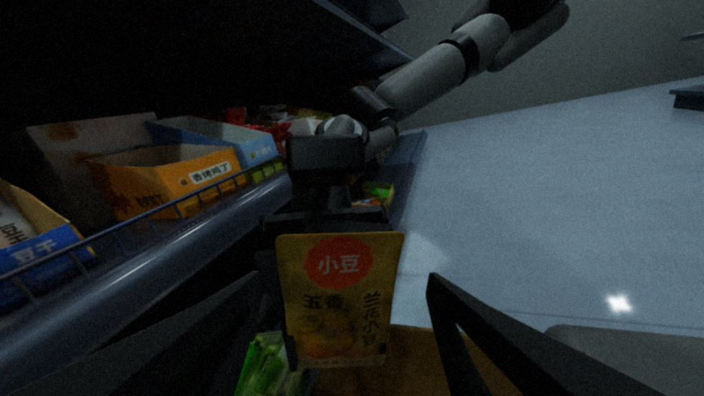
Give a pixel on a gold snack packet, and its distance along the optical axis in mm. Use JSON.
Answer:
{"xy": [344, 287], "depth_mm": 136}

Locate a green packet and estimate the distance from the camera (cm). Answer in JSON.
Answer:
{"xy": [251, 380], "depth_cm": 42.6}

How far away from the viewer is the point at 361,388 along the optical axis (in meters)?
0.332

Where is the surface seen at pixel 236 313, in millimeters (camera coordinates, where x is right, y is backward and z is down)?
(-41, -87, 41)

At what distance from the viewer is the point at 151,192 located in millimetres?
311

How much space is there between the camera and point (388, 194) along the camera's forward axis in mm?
1093

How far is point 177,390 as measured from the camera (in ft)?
1.365

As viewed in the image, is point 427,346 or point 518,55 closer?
point 427,346

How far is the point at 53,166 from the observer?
33.9cm

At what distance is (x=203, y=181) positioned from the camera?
33.6 cm

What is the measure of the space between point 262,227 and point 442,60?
0.291 metres

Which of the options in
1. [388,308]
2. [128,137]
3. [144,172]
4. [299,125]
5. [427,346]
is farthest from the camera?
[299,125]

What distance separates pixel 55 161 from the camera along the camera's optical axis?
0.340 meters

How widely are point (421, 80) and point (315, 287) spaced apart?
27.4 cm

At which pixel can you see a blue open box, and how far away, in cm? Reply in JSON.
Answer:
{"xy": [265, 148], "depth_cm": 43.4}

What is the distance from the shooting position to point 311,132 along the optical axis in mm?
604

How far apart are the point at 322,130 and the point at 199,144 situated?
27.3cm

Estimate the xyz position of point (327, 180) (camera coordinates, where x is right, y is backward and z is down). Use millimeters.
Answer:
(-14, -141, -10)

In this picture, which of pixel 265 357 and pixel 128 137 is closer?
pixel 128 137

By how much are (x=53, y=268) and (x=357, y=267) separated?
10.38 inches
